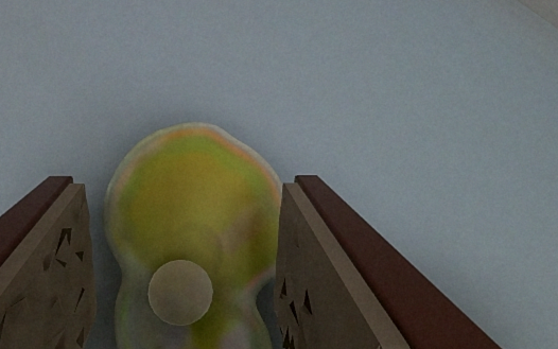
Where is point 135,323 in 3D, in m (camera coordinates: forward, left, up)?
(0.087, 0.030, -0.031)

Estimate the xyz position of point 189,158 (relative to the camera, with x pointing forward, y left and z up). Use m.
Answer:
(0.098, 0.020, 0.003)

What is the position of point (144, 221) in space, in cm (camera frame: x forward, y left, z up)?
(9.3, 2.9, -1.0)

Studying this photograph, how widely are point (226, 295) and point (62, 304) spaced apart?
0.05 meters

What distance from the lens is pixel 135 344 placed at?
8.6 cm

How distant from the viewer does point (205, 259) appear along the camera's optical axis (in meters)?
0.09

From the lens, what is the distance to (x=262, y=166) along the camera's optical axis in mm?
101

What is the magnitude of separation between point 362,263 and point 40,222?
35 millimetres

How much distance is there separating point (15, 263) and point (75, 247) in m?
0.02

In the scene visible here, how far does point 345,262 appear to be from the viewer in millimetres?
44

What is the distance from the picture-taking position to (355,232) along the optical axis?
4.9cm

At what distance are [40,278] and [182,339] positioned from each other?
0.05m

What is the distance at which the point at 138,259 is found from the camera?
3.57 inches

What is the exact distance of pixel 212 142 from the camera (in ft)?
0.33

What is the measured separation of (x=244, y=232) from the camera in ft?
0.32

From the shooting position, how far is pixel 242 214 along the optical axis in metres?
0.10

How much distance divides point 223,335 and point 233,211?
0.03 m
